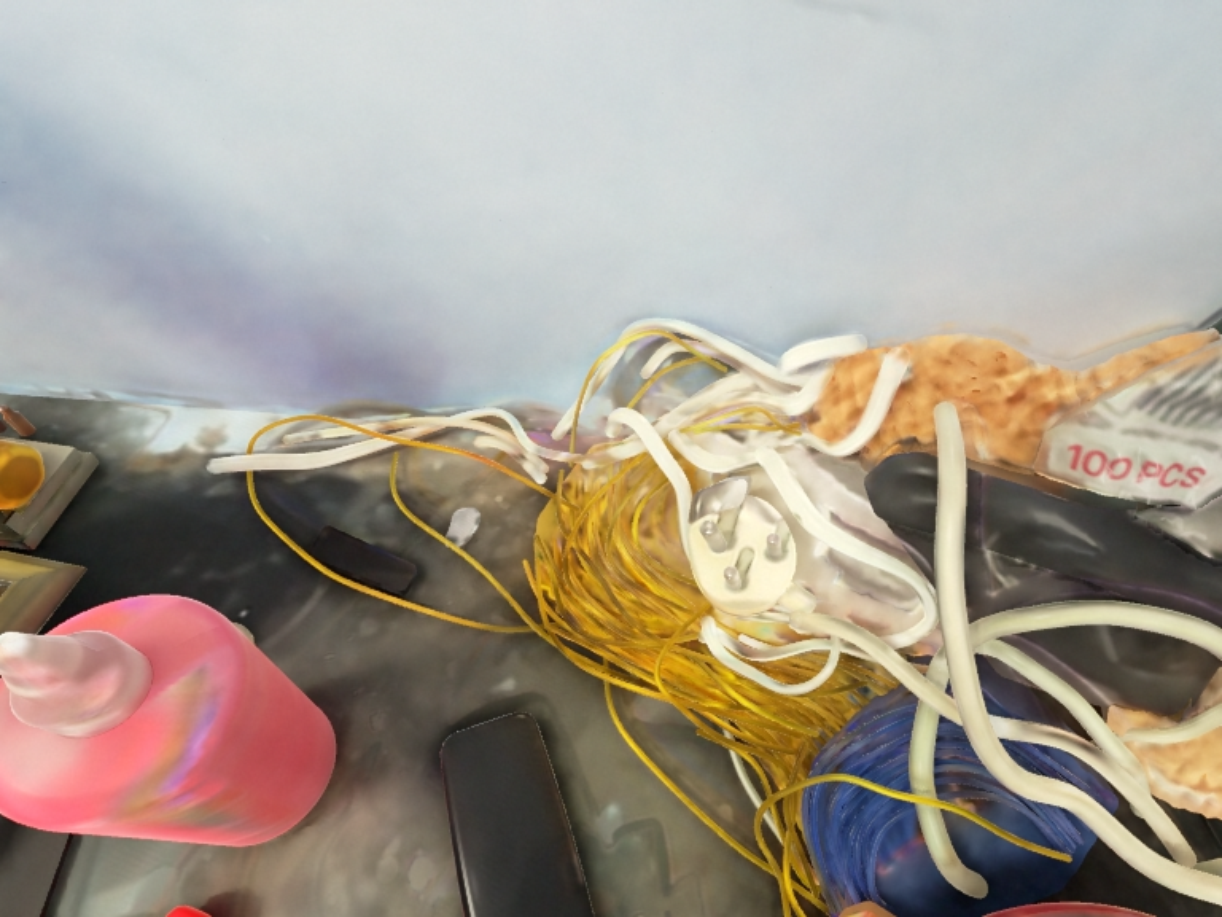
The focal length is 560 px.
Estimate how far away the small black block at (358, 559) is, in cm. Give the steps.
Real size ≈ 5.4 cm
Edge pixels: (315, 540), (411, 583)
Size in pixels = √((411 − 315)² + (583 − 540)²) = 105 px
Distance = focal length × real size / size in pixels = 560 × 5.4 / 105 = 28.8 cm
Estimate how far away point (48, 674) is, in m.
0.109
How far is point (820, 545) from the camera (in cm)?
28.1
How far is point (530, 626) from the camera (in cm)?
28.3
